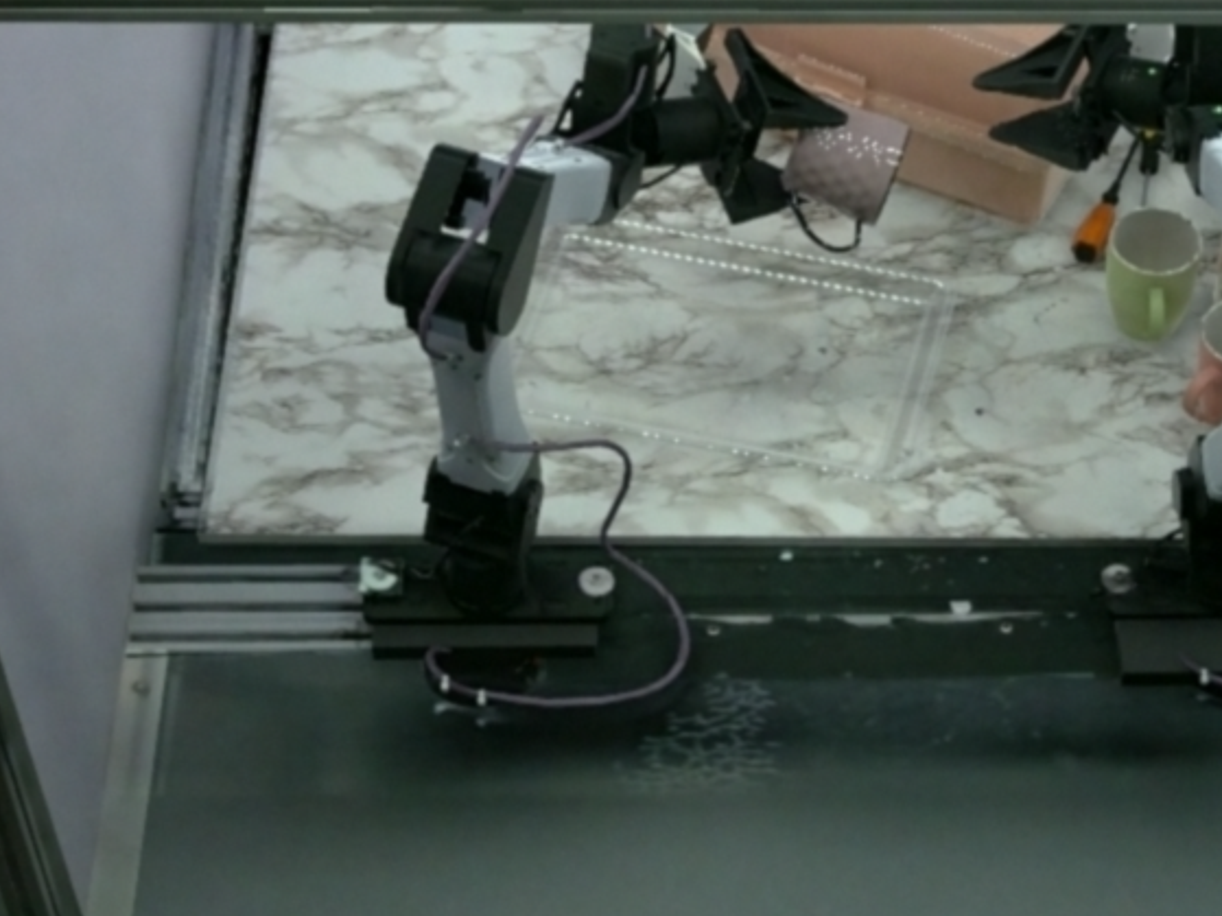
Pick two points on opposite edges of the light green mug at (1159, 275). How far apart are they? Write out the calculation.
Actual size ~ 8.0 cm
Opposite edges: (1106, 275), (1197, 275)
Size in pixels = 1197 - 1106 = 91 px
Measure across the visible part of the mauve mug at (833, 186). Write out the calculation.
Actual size ~ 11.9 cm
Opposite edges: (813, 242), (863, 109)
Size in pixels = sqrt((863 - 813)**2 + (242 - 109)**2) = 142 px
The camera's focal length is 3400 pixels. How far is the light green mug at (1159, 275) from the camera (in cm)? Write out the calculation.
Distance from the camera = focal length * actual size / size in pixels = 3400 * 8.0 / 91 = 298.9 cm
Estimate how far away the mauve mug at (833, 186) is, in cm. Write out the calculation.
Distance from the camera = focal length * actual size / size in pixels = 3400 * 11.9 / 142 = 284.9 cm
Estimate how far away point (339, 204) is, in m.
3.088
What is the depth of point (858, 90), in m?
3.056
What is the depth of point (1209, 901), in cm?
265.3
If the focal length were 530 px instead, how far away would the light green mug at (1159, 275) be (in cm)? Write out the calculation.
Distance from the camera = focal length * actual size / size in pixels = 530 * 8.0 / 91 = 46.6 cm
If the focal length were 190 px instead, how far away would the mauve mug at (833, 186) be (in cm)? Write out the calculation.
Distance from the camera = focal length * actual size / size in pixels = 190 * 11.9 / 142 = 15.9 cm
